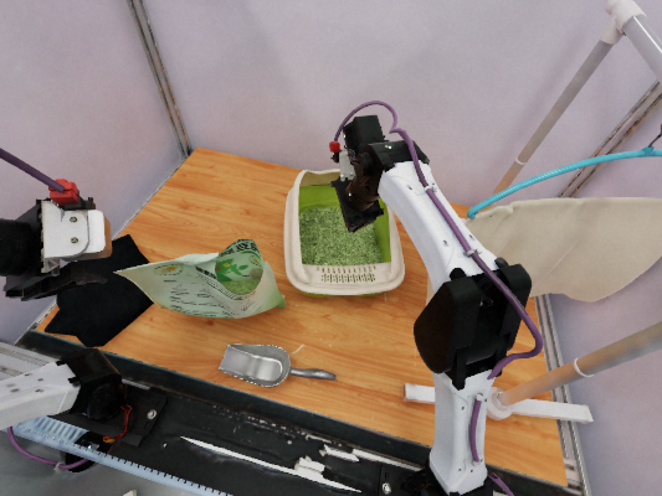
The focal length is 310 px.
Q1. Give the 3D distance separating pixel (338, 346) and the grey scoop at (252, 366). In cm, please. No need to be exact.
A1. Straight line: 19 centimeters.

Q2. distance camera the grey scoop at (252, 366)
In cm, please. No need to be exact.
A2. Close to 65 centimeters.

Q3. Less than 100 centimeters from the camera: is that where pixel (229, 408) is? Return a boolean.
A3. true

